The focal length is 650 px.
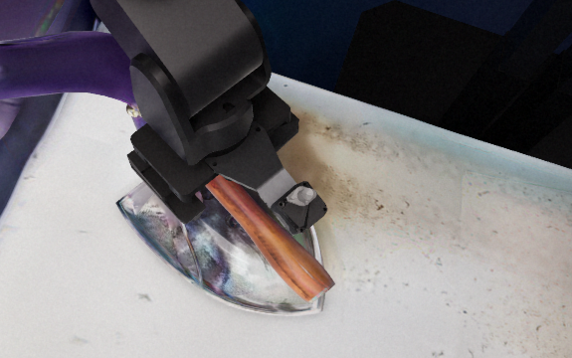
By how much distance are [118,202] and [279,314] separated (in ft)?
0.722

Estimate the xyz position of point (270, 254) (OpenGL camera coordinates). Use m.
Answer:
(-0.016, -0.073, -0.641)

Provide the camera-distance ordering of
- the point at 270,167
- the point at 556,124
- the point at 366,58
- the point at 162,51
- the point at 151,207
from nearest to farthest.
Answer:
the point at 162,51, the point at 270,167, the point at 151,207, the point at 556,124, the point at 366,58

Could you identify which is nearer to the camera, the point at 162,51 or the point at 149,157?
the point at 162,51

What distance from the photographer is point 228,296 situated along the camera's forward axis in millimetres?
722

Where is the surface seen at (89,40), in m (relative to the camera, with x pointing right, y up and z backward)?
(-0.175, 0.123, -0.561)

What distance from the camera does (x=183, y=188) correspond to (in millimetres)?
437

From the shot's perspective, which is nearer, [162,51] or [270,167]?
[162,51]

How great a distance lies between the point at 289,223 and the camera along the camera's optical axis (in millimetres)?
422

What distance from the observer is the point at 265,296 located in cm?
72.2

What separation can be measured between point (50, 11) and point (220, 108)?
1.479 feet

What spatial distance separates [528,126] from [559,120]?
5.8 cm

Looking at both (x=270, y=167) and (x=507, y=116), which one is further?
(x=507, y=116)

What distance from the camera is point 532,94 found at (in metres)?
1.136

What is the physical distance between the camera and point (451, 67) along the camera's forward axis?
4.698ft

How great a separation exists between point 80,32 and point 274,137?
22.2cm

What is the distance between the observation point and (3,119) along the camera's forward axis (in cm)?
67.8

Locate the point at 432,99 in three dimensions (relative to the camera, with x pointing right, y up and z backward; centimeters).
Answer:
(31.4, 17.1, -139.9)

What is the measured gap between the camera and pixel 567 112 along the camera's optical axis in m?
1.072

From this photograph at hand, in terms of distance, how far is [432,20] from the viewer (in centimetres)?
146.9

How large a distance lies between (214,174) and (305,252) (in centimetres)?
22.6

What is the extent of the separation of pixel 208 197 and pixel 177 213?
264 millimetres

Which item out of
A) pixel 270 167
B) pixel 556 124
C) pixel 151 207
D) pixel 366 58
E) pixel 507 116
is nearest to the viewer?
pixel 270 167
